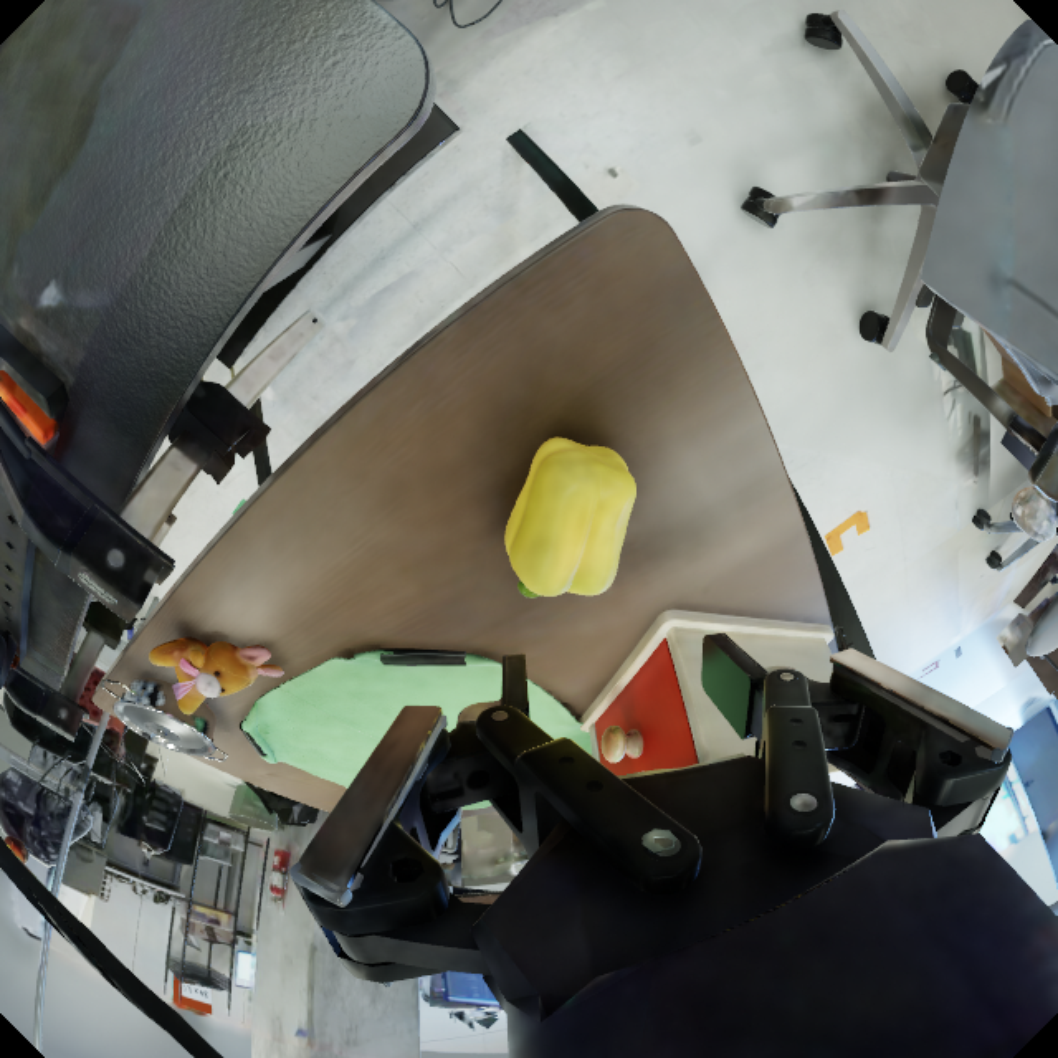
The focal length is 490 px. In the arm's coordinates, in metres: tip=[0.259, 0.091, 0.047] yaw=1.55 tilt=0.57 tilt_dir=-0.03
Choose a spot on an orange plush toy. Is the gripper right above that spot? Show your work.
Orange plush toy: pixel (233, 670)
Where the gripper would land: (599, 585)
Error right in the image ≈ -0.219 m
Error up in the image ≈ -0.095 m
Image right, in the arm's axes = (cos(yaw), sin(yaw)) = (cos(1.55), sin(1.55)) = (0.021, 1.000)
Image up, in the arm's axes = (-sin(yaw), cos(yaw)) = (-1.000, 0.021)
Move = error right × image right + error up × image up = -0.219 × (0.021, 1.000) + (-0.095) × (-1.000, 0.021) = (0.090, -0.221) m
Target = tip + move = (0.259, 0.091) + (0.090, -0.221) = (0.349, -0.130) m
Length of the move = √(0.090² + (-0.221)²) = 0.239 m
Lined up (within 0.02 m)? 0.239 ≥ 0.02, so no
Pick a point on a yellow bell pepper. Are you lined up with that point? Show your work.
Yellow bell pepper: pixel (549, 543)
Where the gripper would land: (599, 585)
Error right in the image ≈ -0.019 m
Error up in the image ≈ 0.022 m
Image right, in the arm's axes = (cos(yaw), sin(yaw)) = (cos(1.55), sin(1.55)) = (0.021, 1.000)
Image up, in the arm's axes = (-sin(yaw), cos(yaw)) = (-1.000, 0.021)
Move = error right × image right + error up × image up = -0.019 × (0.021, 1.000) + 0.022 × (-1.000, 0.021) = (-0.022, -0.019) m
Target = tip + move = (0.259, 0.091) + (-0.022, -0.019) = (0.237, 0.072) m
Length of the move = √((-0.022)² + (-0.019)²) = 0.029 m
Lined up (within 0.02 m)? 0.029 ≥ 0.02, so no
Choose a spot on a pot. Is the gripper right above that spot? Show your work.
Pot: pixel (202, 721)
Where the gripper would land: (599, 585)
Error right in the image ≈ -0.303 m
Error up in the image ≈ -0.180 m
Image right, in the arm's axes = (cos(yaw), sin(yaw)) = (cos(1.55), sin(1.55)) = (0.021, 1.000)
Image up, in the arm's axes = (-sin(yaw), cos(yaw)) = (-1.000, 0.021)
Move = error right × image right + error up × image up = -0.303 × (0.021, 1.000) + (-0.180) × (-1.000, 0.021) = (0.174, -0.307) m
Target = tip + move = (0.259, 0.091) + (0.174, -0.307) = (0.433, -0.216) m
Length of the move = √(0.174² + (-0.307)²) = 0.353 m
Lined up (within 0.02 m)? 0.353 ≥ 0.02, so no
